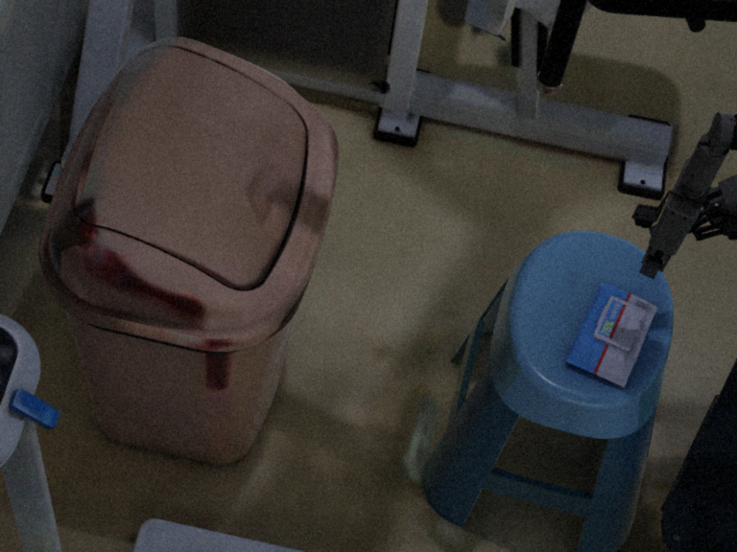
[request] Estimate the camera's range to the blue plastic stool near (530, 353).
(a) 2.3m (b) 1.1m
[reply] (a) 2.3m
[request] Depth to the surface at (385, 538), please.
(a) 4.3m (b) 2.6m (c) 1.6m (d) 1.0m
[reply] (b) 2.6m
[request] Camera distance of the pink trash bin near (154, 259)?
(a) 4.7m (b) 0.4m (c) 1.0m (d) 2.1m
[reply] (d) 2.1m
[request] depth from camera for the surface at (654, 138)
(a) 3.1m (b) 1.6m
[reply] (a) 3.1m
